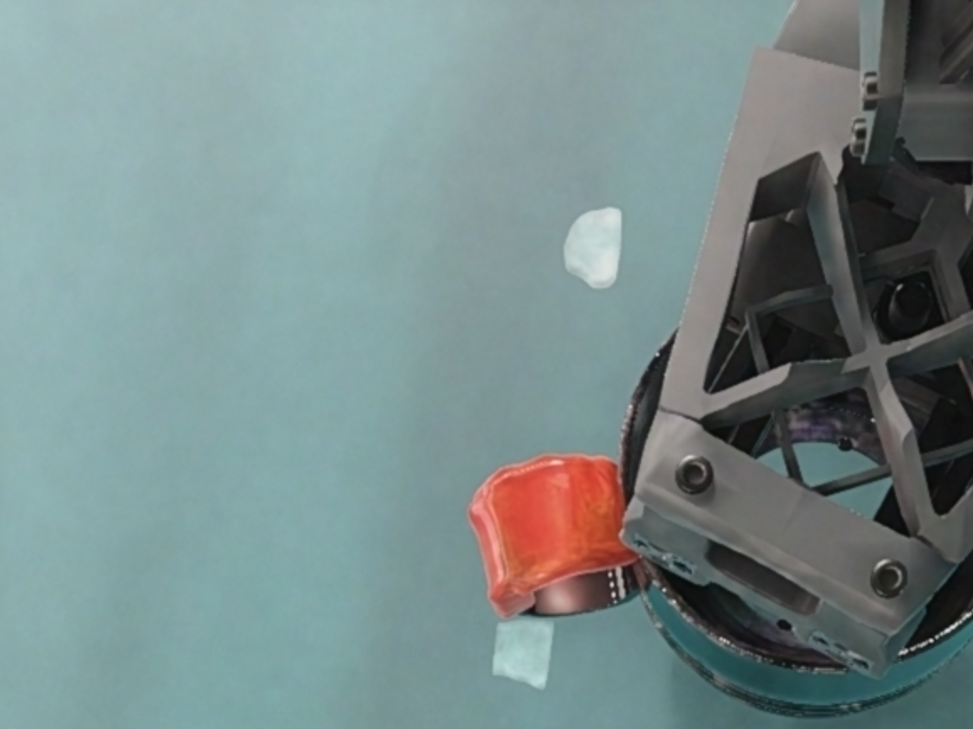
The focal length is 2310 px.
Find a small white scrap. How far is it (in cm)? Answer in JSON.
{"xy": [527, 638], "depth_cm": 48.8}
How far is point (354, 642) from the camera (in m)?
0.490
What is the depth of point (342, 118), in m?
0.521
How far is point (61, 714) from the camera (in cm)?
48.9
